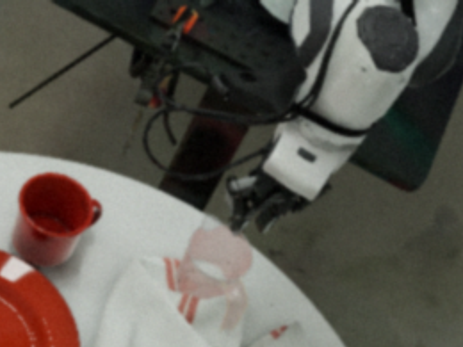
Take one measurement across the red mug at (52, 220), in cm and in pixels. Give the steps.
True size ~ 8.9 cm
Edge pixels: (19, 195), (78, 241)
Size in the image = sqrt((78 - 19)**2 + (241 - 195)**2) = 75 px
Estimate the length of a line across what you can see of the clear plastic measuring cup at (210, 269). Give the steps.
True size ~ 8.9 cm
Edge pixels: (185, 253), (247, 293)
Size in the image = sqrt((247 - 185)**2 + (293 - 253)**2) = 74 px
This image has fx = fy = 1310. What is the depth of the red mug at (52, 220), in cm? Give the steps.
Depth = focal length * true size / size in the image = 1310 * 8.9 / 75 = 155.5 cm
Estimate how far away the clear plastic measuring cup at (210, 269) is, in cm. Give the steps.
Depth = focal length * true size / size in the image = 1310 * 8.9 / 74 = 157.6 cm
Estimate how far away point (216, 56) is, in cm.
179.4
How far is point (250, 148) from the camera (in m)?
2.81
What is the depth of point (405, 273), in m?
2.76
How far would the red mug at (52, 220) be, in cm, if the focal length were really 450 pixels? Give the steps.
Depth = focal length * true size / size in the image = 450 * 8.9 / 75 = 53.4 cm
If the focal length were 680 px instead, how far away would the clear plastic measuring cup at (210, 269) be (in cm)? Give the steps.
Depth = focal length * true size / size in the image = 680 * 8.9 / 74 = 81.8 cm
